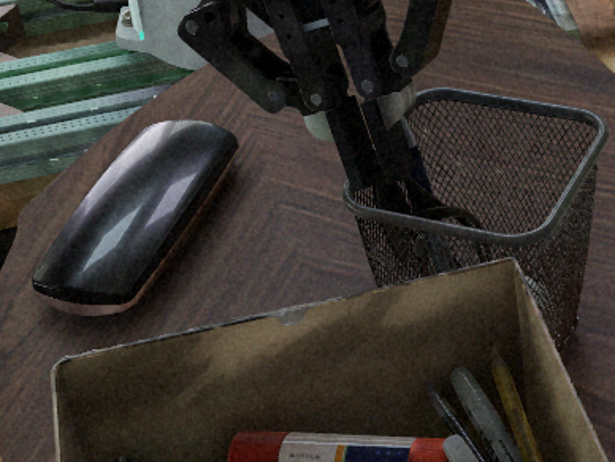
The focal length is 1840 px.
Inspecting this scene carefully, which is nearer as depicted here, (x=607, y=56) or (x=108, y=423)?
(x=108, y=423)

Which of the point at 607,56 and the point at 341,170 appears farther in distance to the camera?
the point at 607,56

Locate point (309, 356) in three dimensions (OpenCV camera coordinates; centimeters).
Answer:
(0.1, 5.3, 78.2)

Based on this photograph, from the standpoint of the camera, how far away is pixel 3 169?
1414 mm

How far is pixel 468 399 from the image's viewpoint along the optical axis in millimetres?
782

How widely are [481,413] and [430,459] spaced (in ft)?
0.134

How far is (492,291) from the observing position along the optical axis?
779 millimetres

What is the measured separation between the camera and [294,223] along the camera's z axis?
1001mm

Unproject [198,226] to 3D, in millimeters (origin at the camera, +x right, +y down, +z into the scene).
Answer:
(-60, -3, 1010)

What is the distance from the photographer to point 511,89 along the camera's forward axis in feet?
3.529

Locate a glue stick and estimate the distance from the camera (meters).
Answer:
[404,461], 0.747 meters

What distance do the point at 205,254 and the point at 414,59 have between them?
25.4 cm

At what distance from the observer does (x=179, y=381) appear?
77.6 centimetres

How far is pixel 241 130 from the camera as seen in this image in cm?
107.9

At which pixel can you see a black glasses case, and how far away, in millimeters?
(160, 219), 978 millimeters

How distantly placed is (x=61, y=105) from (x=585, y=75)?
497 millimetres

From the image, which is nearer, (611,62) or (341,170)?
(341,170)

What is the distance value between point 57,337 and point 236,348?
20.4 cm

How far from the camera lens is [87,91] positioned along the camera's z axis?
1.480 m
